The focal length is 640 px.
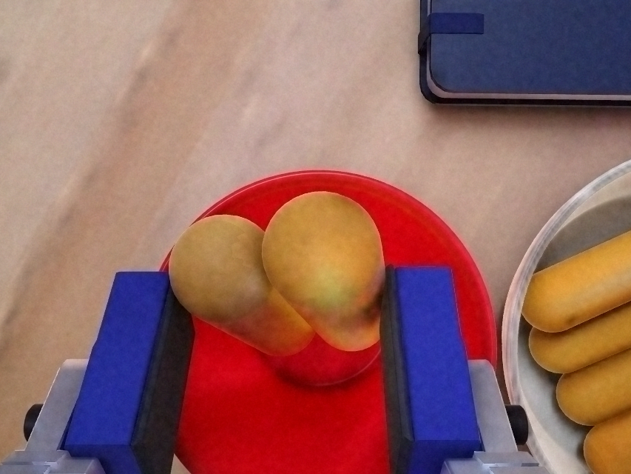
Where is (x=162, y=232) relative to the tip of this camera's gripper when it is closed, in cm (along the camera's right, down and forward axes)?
(-4.7, -1.3, 10.1)

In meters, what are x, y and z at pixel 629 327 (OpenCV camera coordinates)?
(0.096, 0.028, 0.193)

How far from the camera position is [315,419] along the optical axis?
0.625 ft

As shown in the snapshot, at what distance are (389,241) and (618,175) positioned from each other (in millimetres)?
64

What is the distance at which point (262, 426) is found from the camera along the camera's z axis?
17.5 centimetres

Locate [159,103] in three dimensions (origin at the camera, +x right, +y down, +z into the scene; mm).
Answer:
(-54, -47, 224)

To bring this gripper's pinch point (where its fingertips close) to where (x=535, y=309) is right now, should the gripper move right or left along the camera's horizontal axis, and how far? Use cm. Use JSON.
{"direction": "right", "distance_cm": 7.0}

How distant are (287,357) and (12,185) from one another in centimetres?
11.2

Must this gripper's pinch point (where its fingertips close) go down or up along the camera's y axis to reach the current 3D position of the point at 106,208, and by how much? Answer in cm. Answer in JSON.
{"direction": "up", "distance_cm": 2.2}

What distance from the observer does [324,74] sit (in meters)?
0.223

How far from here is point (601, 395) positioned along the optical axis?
0.193 meters

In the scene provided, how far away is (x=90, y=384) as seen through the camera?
97 mm

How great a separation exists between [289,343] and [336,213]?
60mm

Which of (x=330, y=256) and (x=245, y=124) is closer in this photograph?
(x=330, y=256)

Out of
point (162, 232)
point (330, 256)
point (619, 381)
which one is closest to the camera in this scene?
point (330, 256)

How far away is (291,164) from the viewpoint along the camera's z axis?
222 millimetres

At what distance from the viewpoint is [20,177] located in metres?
0.224

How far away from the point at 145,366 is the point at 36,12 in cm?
17.6

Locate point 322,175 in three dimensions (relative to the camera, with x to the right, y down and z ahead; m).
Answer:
(0.001, -0.013, 0.138)

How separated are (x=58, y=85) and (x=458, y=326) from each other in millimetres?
179

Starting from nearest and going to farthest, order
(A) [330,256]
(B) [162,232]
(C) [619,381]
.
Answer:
(A) [330,256]
(C) [619,381]
(B) [162,232]

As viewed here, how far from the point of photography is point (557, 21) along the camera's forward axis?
20.1cm

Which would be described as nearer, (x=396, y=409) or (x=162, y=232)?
(x=396, y=409)

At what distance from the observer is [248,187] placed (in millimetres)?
138

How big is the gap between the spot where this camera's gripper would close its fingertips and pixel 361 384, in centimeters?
10.0
